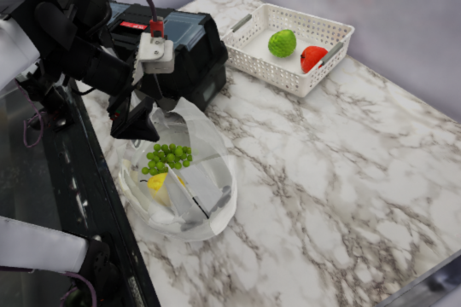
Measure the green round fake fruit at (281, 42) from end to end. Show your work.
Physical size ≈ 7.2 cm
Edges: (276, 32), (288, 56)
Size in pixels = √((288 − 276)² + (56 − 32)²) = 27 px
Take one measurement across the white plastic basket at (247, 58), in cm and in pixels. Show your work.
Physical size ≈ 29.8 cm
Edges: (238, 22), (335, 65)
Size in pixels = √((335 − 238)² + (65 − 22)²) = 106 px
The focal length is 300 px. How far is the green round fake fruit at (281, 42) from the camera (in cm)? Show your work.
Depth = focal length × physical size ÷ size in pixels = 300 × 7.2 ÷ 27 = 80.0 cm
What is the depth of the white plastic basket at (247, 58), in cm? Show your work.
Depth = focal length × physical size ÷ size in pixels = 300 × 29.8 ÷ 106 = 84.3 cm
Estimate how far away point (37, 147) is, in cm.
89.2
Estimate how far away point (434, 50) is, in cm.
59.7
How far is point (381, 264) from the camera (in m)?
0.504
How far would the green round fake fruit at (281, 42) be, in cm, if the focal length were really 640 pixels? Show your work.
Depth = focal length × physical size ÷ size in pixels = 640 × 7.2 ÷ 27 = 170.7 cm
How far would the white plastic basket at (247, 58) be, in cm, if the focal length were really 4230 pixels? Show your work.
Depth = focal length × physical size ÷ size in pixels = 4230 × 29.8 ÷ 106 = 1189.2 cm
